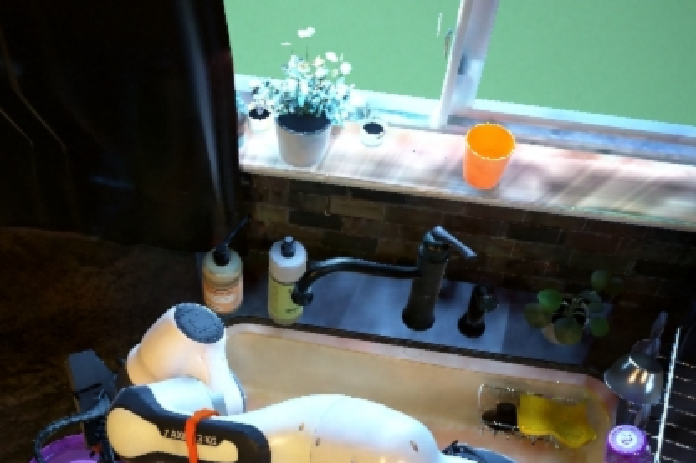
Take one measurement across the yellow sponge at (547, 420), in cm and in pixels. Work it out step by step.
Physical size ≈ 12.6 cm
Edge pixels: (517, 418), (590, 424)
Size in the image = √((590 - 517)² + (424 - 418)²) = 73 px
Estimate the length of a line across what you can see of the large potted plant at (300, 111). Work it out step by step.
Physical size ≈ 12.6 cm
Edge pixels: (274, 123), (349, 90)
Size in the image = √((349 - 274)² + (123 - 90)²) = 82 px
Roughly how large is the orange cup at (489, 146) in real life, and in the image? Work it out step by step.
Physical size ≈ 10.2 cm
Edge pixels: (489, 123), (489, 188)
Size in the image = 188 - 123 = 65 px
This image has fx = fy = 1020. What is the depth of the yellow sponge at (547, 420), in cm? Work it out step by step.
Depth = focal length × physical size / size in the image = 1020 × 12.6 / 73 = 176.1 cm
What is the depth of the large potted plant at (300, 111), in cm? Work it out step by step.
Depth = focal length × physical size / size in the image = 1020 × 12.6 / 82 = 156.7 cm
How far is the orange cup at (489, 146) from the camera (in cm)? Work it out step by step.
Depth = focal length × physical size / size in the image = 1020 × 10.2 / 65 = 160.1 cm
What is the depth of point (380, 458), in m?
1.03
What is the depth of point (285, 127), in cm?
157.7
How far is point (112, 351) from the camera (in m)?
1.76
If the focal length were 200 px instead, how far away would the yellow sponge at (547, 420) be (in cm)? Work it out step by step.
Depth = focal length × physical size / size in the image = 200 × 12.6 / 73 = 34.5 cm
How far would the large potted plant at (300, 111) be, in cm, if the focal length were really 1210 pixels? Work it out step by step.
Depth = focal length × physical size / size in the image = 1210 × 12.6 / 82 = 185.9 cm
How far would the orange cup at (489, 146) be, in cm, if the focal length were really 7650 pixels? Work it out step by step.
Depth = focal length × physical size / size in the image = 7650 × 10.2 / 65 = 1200.5 cm
